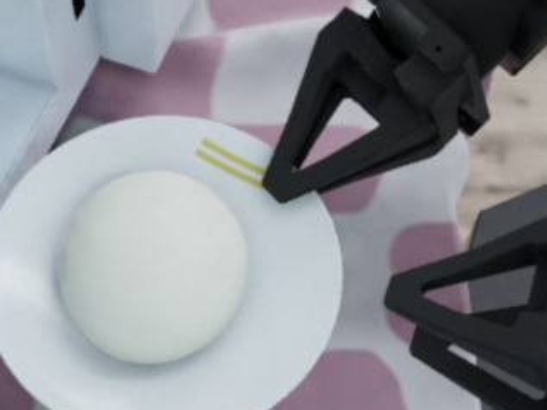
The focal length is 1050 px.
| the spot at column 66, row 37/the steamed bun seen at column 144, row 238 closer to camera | The steamed bun seen at column 144, row 238 |
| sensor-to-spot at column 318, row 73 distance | 18.8 inches |
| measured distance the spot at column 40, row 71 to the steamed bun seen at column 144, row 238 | 6.1 inches |
